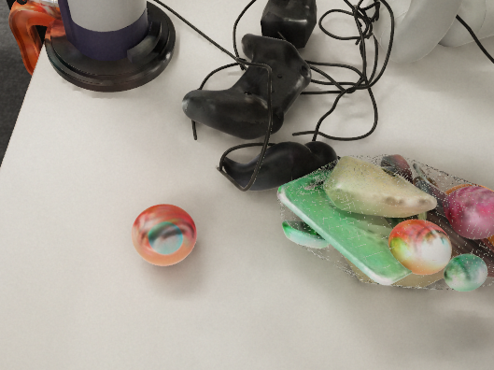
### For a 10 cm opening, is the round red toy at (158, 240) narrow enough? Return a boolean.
True

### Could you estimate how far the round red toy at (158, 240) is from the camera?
40.6 cm from the camera.

